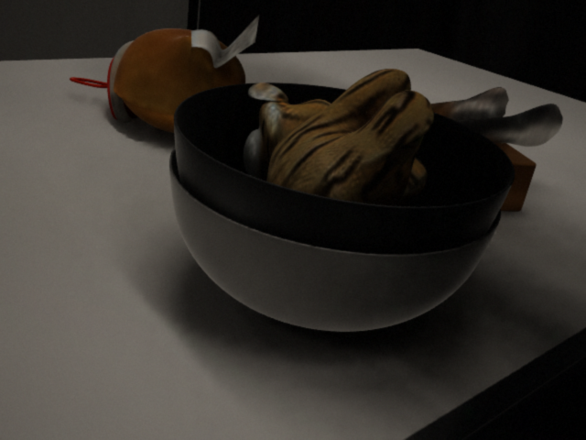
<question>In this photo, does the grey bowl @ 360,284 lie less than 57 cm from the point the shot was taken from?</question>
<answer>yep</answer>
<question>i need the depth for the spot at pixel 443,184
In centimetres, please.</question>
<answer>About 37.1 cm.</answer>
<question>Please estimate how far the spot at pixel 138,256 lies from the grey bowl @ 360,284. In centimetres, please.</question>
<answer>About 15.1 cm.</answer>
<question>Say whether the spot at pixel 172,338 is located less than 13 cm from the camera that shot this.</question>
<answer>nope</answer>
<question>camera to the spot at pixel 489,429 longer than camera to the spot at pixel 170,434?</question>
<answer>nope</answer>
